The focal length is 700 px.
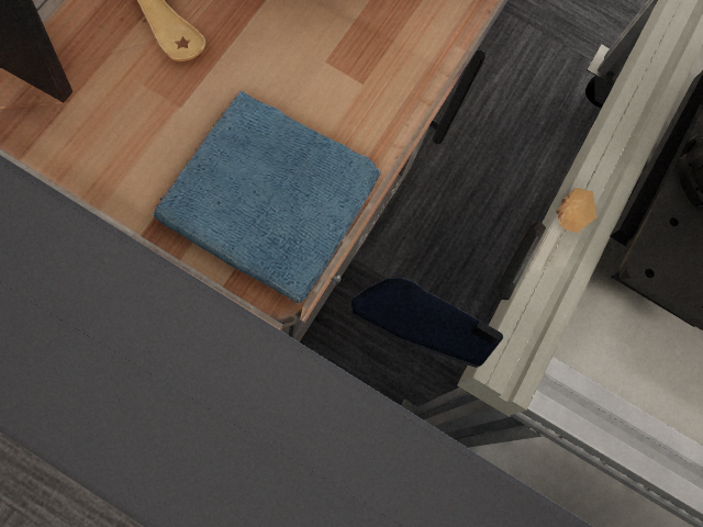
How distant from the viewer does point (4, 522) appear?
848 millimetres

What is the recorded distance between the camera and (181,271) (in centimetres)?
20.0

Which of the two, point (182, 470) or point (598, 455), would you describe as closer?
point (182, 470)

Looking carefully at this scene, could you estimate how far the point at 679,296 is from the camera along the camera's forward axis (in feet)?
1.41

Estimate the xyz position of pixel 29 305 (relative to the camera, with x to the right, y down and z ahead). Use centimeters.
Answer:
(-8.8, 1.2, 19.2)

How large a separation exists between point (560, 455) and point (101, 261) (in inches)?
26.20

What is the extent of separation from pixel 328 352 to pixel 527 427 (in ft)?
1.65

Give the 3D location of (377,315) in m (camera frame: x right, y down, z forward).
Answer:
(0.016, 0.032, 0.430)

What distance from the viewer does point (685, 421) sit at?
486 millimetres

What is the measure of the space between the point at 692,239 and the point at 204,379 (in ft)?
1.18

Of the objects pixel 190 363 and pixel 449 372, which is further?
pixel 449 372

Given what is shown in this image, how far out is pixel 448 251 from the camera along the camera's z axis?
101.4 cm

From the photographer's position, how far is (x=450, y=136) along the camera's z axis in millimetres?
1069

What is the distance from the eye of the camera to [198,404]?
190 millimetres

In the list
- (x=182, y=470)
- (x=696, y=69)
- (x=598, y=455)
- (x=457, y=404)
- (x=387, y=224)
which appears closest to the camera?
(x=182, y=470)

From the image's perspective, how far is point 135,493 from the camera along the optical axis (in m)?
0.18

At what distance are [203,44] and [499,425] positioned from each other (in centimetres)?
35.5
